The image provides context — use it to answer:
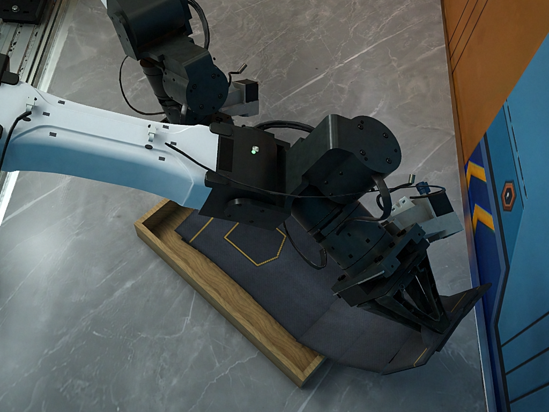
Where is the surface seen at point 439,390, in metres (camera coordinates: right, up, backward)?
(0.218, -0.242, -0.758)

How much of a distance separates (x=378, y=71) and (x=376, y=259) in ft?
1.974

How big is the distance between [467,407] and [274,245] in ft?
1.098

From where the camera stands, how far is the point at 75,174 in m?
0.487

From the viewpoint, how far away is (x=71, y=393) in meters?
0.727

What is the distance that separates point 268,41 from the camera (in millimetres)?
1056

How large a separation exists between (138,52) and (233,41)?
0.400m

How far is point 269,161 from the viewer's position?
519 mm

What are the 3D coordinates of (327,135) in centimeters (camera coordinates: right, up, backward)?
(4.4, 5.8, -47.2)

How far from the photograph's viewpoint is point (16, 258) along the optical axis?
0.814 metres

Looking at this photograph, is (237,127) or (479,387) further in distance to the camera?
(479,387)

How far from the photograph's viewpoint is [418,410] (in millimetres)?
743

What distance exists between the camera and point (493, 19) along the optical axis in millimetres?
891

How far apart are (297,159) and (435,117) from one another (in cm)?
55.2

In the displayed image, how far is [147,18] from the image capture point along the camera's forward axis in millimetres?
656

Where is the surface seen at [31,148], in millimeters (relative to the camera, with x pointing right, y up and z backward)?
(-190, 45, -451)

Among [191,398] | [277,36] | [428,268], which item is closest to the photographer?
[428,268]

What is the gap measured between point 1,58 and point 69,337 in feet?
1.387

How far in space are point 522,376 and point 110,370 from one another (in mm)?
520

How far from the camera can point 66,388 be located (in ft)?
2.394

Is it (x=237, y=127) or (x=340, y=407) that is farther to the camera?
(x=340, y=407)

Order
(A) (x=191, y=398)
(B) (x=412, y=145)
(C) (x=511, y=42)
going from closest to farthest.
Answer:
1. (A) (x=191, y=398)
2. (C) (x=511, y=42)
3. (B) (x=412, y=145)

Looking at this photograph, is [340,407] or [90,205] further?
[90,205]
